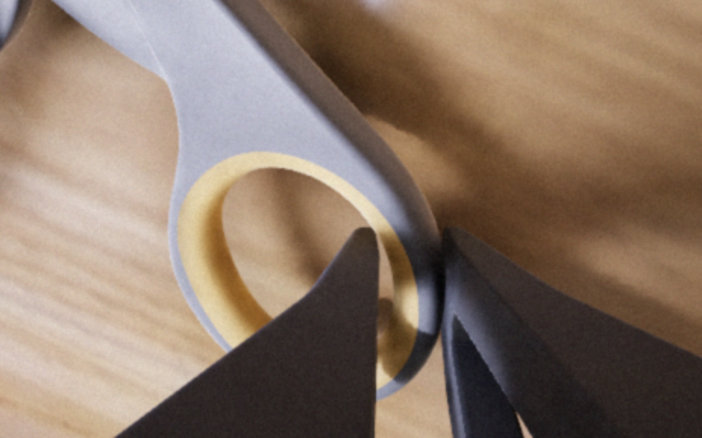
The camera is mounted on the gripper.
1. Which one's nearer, the surface at <70, 97> or the surface at <196, 185>?
Of the surface at <70, 97> and the surface at <196, 185>, the lower depth value goes to the surface at <196, 185>.
2. Quick one: depth of the surface at <466, 94>?
Relative to the camera, the surface at <466, 94> sits at a depth of 10.4 cm.
3. Roughly how far is the surface at <466, 94> from the surface at <70, 97> in the actual scene?
The distance from the surface at <466, 94> to the surface at <70, 97> is 7.2 cm.
4. Could you estimate how far the surface at <426, 70> is from the camera?
The surface at <426, 70> has a depth from the camera of 10.3 cm.
5. Distance of the surface at <88, 47> from the lens?
In camera coordinates, the surface at <88, 47> has a depth of 11.6 cm.
6. How far off is the surface at <293, 200> from whoever took this picture?
The depth of the surface at <293, 200> is 12.1 cm.
7. distance camera the surface at <576, 205>
The distance between the camera and the surface at <576, 205> comes out to 10.8 cm.
